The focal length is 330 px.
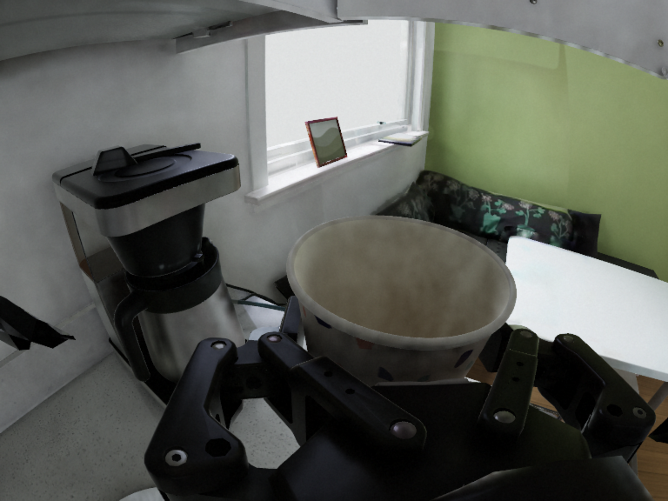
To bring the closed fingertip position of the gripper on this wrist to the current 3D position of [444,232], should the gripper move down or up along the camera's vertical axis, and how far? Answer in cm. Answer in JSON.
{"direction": "up", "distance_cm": 3.7}

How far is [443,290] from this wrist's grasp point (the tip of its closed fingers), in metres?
0.03

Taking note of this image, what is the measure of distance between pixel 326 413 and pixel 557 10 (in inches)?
15.38

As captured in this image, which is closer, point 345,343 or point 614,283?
point 345,343

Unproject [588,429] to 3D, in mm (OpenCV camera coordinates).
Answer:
(77, 54, 68)

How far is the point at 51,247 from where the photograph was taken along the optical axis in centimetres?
38.3

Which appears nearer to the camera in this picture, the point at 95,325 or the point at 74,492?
the point at 74,492

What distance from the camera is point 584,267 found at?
3.775ft

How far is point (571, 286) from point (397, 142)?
955mm

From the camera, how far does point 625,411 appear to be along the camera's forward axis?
0.198 feet

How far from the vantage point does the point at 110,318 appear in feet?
1.32

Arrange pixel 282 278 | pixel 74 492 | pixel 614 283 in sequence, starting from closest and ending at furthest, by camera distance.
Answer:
pixel 74 492 < pixel 282 278 < pixel 614 283

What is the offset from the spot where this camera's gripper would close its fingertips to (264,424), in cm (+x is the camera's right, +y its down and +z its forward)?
(-12.3, 21.7, 24.9)

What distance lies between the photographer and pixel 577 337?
10.4cm

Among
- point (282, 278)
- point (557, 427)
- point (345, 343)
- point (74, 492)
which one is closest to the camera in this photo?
point (557, 427)

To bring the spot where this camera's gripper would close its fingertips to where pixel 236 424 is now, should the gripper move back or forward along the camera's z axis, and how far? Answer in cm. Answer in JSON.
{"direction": "forward", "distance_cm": 24.4}

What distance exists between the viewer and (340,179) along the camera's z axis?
1171 millimetres

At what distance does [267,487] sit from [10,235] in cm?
52.9

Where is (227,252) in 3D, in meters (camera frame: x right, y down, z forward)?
(-0.256, 0.005, 0.764)

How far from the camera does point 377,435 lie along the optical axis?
0.06 m

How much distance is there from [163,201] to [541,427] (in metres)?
0.31

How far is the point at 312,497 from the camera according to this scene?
5.2 cm

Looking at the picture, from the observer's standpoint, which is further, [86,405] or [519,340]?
[86,405]

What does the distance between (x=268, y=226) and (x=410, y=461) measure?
2.783 feet

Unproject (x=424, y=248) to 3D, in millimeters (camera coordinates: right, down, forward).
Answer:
(45, -1, 161)

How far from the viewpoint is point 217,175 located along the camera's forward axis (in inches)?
12.43

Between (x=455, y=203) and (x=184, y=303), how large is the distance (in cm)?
180.8
